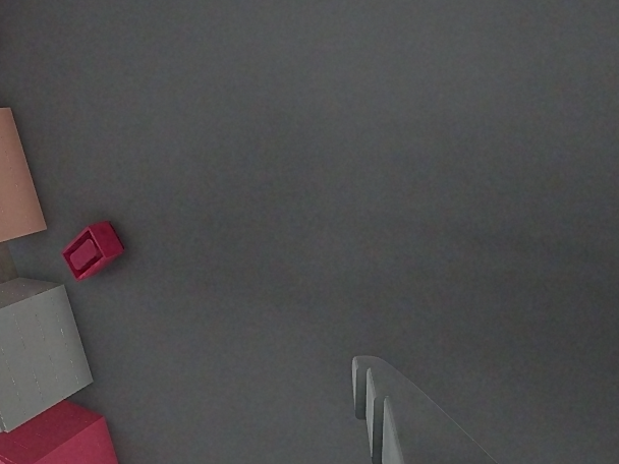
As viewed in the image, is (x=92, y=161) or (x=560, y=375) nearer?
(x=560, y=375)

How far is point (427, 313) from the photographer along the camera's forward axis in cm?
13.7

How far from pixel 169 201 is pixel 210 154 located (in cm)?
3.2

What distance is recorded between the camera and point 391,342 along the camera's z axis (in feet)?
0.480

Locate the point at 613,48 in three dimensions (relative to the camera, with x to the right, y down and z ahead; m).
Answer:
(0.064, -0.038, 0.096)

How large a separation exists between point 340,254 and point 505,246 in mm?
50

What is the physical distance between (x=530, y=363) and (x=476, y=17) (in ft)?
0.298

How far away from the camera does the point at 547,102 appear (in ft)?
0.344

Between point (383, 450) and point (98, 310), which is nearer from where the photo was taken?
point (383, 450)

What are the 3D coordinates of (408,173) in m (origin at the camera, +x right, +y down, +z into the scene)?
(0.028, -0.016, 0.127)

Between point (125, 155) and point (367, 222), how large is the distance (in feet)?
0.361

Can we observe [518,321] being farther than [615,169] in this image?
Yes

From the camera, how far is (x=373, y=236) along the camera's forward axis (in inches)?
5.47

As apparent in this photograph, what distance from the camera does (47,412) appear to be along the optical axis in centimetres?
28.3

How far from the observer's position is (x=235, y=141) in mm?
157

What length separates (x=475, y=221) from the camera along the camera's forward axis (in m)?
0.121

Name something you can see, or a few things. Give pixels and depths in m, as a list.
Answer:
- small red brick (96, 249): 0.202 m

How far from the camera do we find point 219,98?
15.5cm
